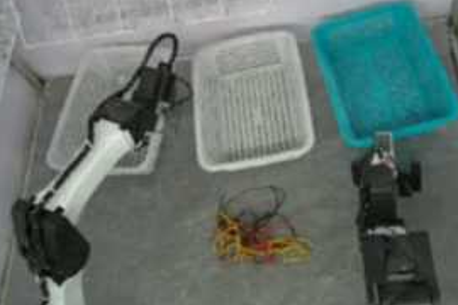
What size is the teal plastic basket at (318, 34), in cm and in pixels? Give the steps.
Actual size ≈ 26.5 cm
Edges: (327, 92), (437, 57)
Size in the image = √((437 - 327)² + (92 - 57)²) = 115 px
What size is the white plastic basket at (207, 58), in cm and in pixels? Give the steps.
Actual size ≈ 26.7 cm
Edges: (195, 111), (306, 91)
Size in the image = √((306 - 195)² + (111 - 91)²) = 113 px
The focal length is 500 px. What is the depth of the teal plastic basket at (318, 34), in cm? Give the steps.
Distance = focal length · actual size / size in the image = 500 · 26.5 / 115 = 115.2 cm
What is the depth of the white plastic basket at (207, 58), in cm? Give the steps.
Distance = focal length · actual size / size in the image = 500 · 26.7 / 113 = 118.1 cm
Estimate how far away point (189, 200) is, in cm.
118.8
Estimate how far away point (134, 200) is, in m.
1.211
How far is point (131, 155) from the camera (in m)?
1.266
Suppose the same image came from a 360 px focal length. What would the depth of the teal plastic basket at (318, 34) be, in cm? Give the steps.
Distance = focal length · actual size / size in the image = 360 · 26.5 / 115 = 83.0 cm
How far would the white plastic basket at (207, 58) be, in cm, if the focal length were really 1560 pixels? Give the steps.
Distance = focal length · actual size / size in the image = 1560 · 26.7 / 113 = 368.6 cm
